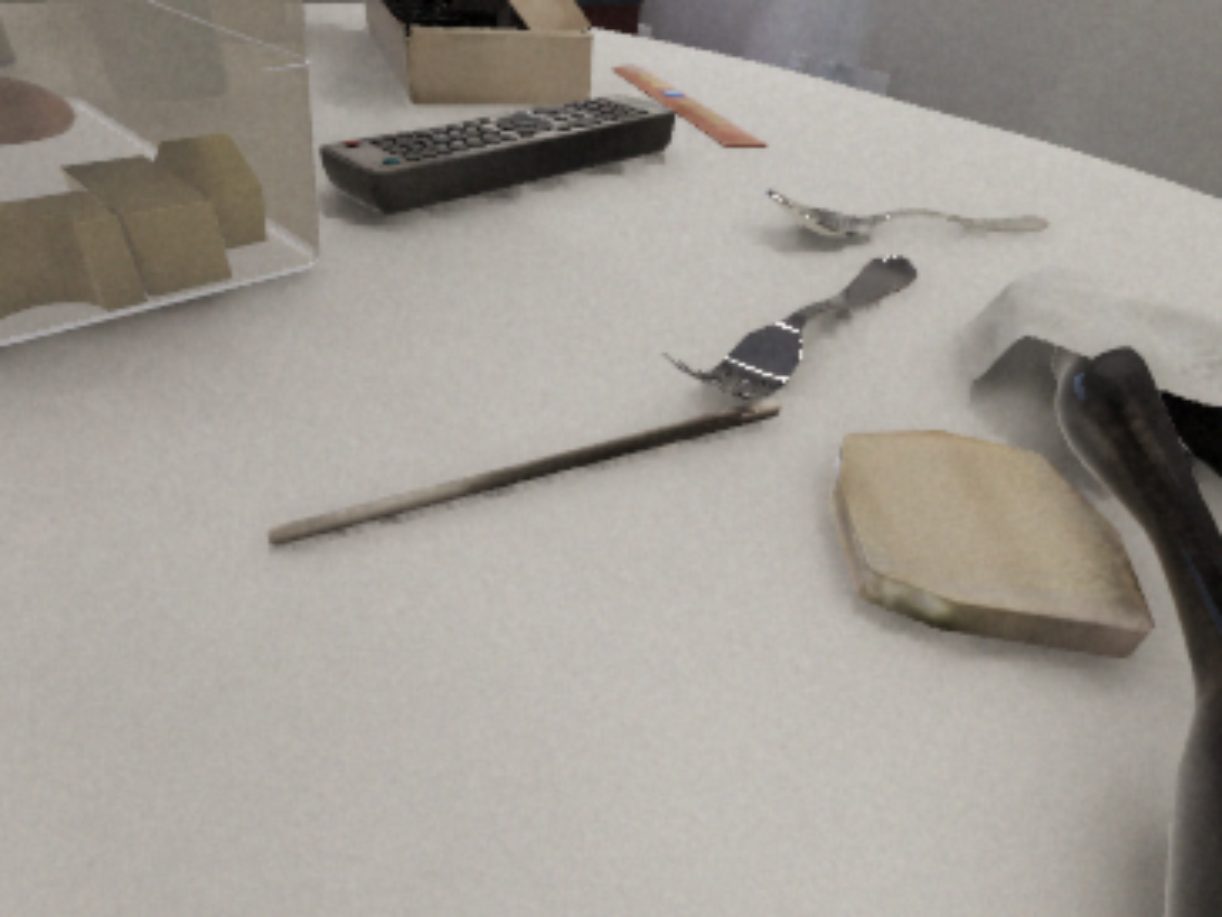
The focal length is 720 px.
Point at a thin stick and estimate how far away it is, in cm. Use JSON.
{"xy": [478, 482], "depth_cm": 18.7}
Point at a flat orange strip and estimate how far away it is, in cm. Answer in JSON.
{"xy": [673, 99], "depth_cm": 53.1}
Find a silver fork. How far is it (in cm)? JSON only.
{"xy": [770, 354], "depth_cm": 24.8}
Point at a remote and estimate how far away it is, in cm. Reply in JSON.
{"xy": [444, 149], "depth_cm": 33.4}
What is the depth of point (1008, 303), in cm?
24.5
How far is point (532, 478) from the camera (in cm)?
19.5
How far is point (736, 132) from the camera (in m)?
0.473
